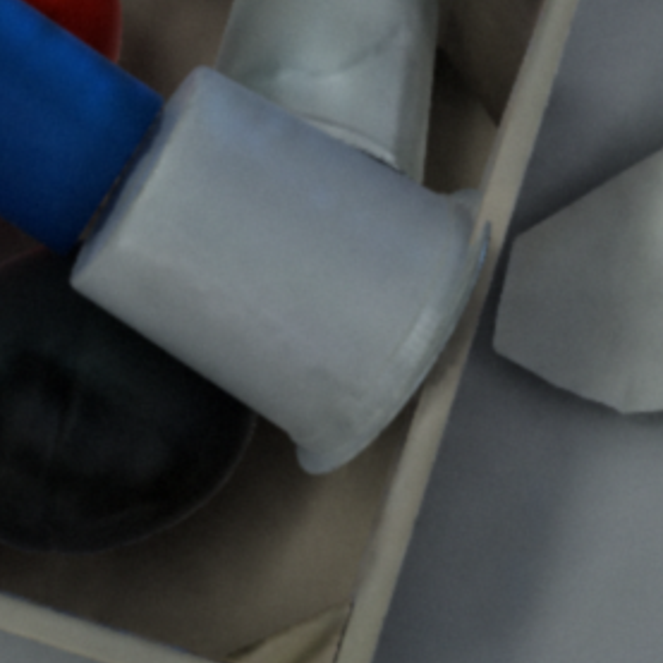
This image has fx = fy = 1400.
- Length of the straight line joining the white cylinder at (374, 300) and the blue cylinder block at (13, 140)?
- Roughly 2.3 in.
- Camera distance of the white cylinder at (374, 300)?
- 7.6 in, roughly.
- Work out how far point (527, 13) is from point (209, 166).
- Roughly 2.7 in.
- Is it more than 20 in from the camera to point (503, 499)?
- no
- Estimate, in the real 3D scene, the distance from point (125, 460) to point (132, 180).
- Just about 1.6 in.
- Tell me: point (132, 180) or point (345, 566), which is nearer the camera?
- Point (132, 180), I think.
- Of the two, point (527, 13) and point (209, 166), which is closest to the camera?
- Pretty sure it's point (209, 166).
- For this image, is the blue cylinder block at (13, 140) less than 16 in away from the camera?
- yes
